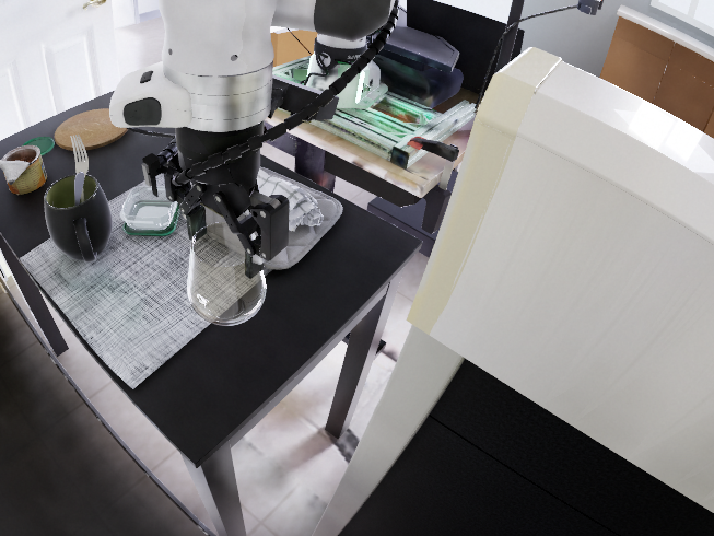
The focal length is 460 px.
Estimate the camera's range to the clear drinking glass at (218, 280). 17.5 inches
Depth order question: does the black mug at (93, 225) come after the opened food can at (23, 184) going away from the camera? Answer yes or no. no
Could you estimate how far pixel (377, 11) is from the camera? 13.0 inches
